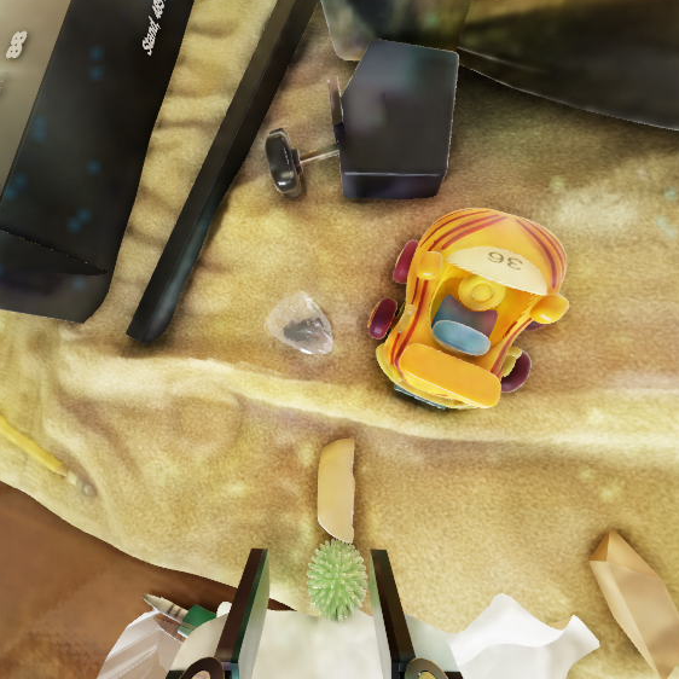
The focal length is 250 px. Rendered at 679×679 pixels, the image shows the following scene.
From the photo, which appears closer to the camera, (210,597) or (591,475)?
(591,475)

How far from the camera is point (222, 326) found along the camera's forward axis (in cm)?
20.2

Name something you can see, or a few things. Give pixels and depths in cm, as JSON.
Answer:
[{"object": "yellow pencil", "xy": [36, 453], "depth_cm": 19.4}, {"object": "curved tan strip", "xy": [336, 514], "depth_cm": 15.7}, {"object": "long black bar", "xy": [201, 201], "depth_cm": 19.1}]

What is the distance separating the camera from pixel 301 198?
20.4cm

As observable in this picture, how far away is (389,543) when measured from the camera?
0.552 feet

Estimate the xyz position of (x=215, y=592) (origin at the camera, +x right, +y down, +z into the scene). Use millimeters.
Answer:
(-98, 198, 184)

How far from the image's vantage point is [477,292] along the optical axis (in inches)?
5.45

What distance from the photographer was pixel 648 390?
161 millimetres

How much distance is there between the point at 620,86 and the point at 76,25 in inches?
13.74

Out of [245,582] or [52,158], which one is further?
[52,158]

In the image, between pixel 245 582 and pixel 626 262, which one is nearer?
pixel 245 582

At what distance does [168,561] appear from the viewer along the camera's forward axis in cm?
17.8

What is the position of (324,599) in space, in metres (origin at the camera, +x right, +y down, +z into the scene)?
(-0.010, 0.152, 0.140)

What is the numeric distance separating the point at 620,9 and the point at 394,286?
0.599 ft

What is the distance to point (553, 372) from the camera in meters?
0.17

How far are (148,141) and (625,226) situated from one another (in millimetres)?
370

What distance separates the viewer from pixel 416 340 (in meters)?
0.14

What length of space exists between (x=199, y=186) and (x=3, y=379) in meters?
0.25
